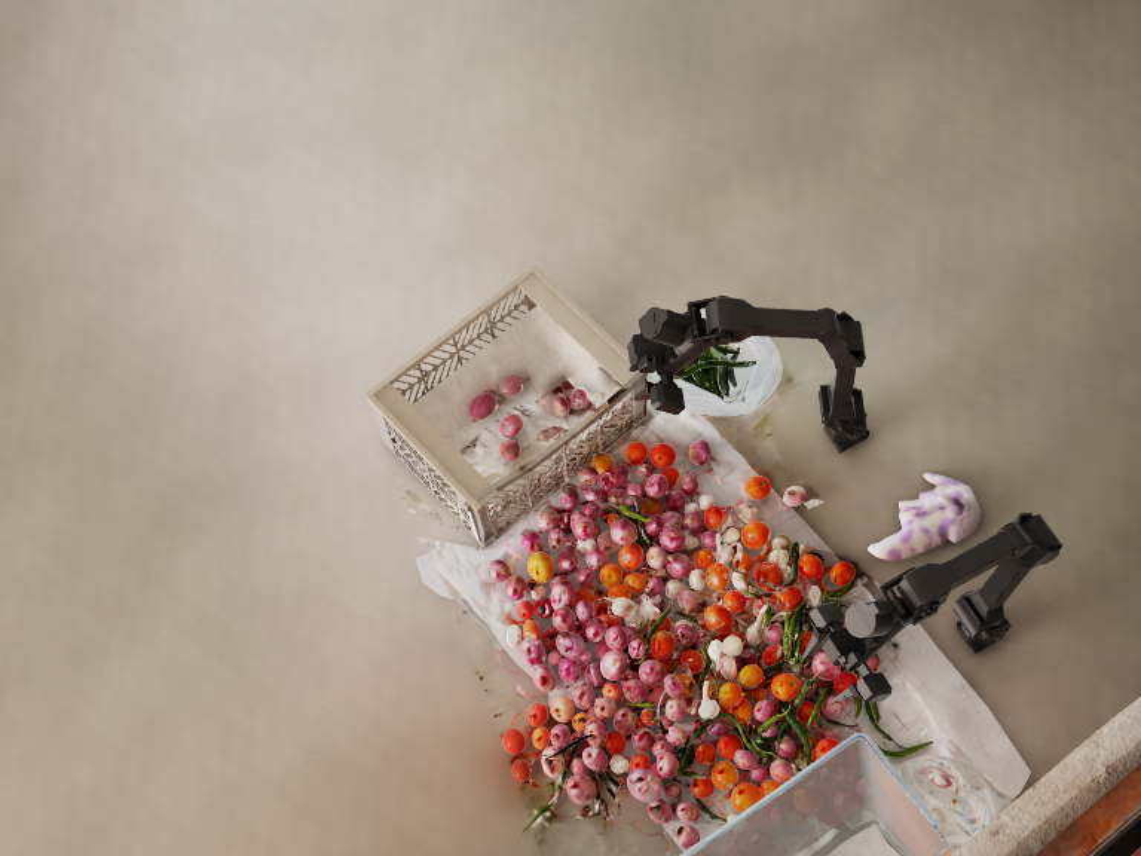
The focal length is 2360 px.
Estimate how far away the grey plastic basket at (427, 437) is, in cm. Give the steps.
Physical size ~ 44.5 cm
Edge pixels: (417, 477), (601, 328)
Size in pixels = sqrt((601 - 417)**2 + (477 - 328)**2) = 237 px
Distance = focal length * physical size / size in pixels = 2360 * 44.5 / 237 = 443.1 cm
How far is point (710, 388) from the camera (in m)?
4.52
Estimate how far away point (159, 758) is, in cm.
428.8
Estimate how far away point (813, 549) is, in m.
4.38
